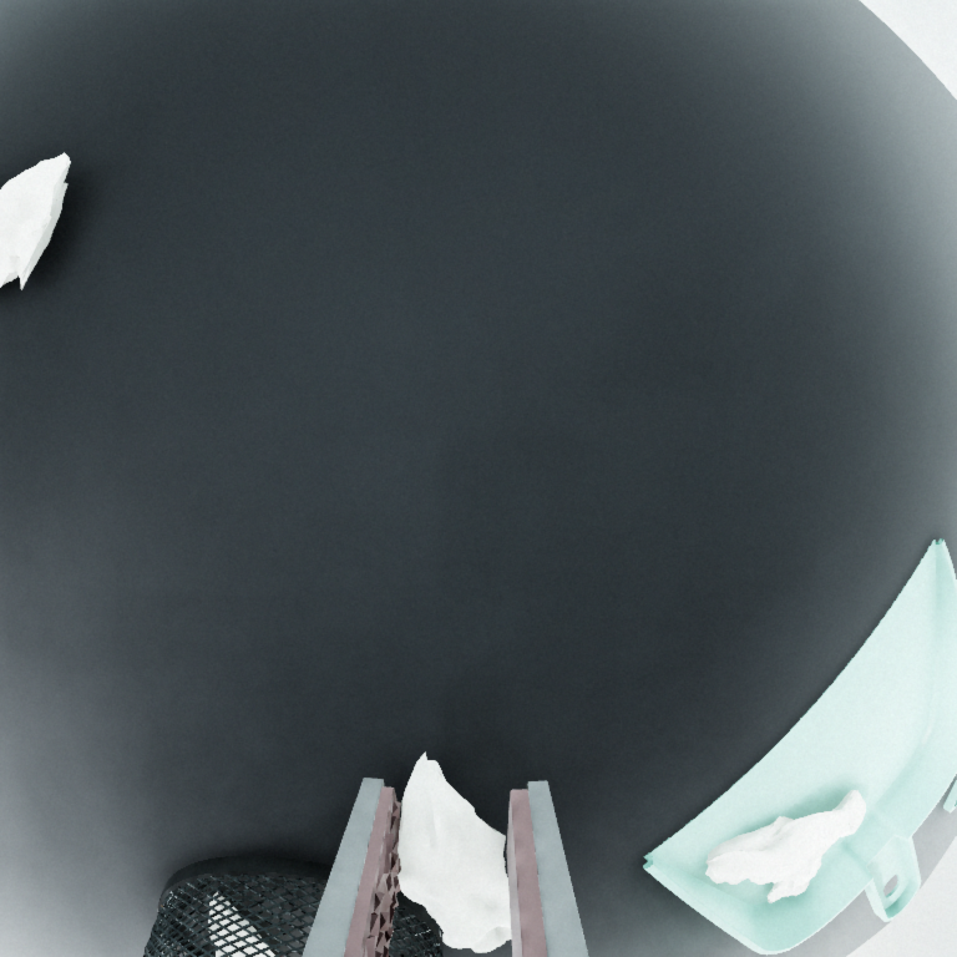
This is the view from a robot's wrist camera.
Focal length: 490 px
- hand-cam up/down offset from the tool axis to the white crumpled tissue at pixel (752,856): 7 centimetres down
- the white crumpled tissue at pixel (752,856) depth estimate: 11 centimetres
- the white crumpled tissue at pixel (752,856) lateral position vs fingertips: 9 centimetres right
